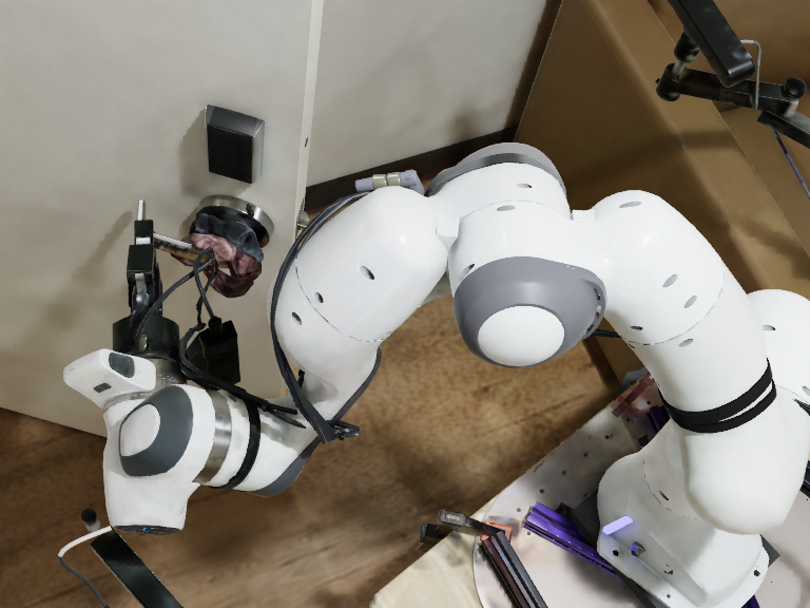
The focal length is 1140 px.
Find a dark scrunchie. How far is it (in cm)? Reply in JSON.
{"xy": [201, 221], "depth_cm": 129.0}
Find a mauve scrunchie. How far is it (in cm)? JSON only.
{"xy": [240, 270], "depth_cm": 129.0}
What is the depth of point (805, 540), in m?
1.46
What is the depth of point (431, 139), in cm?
241.7
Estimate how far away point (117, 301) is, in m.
1.62
